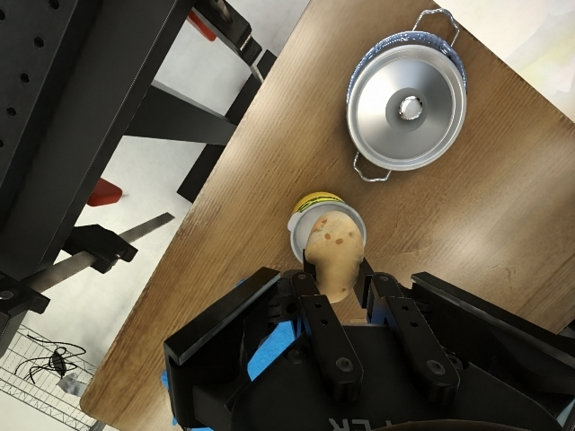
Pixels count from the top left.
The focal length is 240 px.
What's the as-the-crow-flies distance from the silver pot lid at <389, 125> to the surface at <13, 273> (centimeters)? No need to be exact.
I'd say 35cm.

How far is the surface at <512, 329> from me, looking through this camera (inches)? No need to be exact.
3in, roughly.

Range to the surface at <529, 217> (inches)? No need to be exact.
Somewhere near 10in.

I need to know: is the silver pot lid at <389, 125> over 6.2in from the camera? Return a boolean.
True

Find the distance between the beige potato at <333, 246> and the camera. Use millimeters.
Somewhere near 135mm.

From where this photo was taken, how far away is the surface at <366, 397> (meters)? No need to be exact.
About 0.06m from the camera.

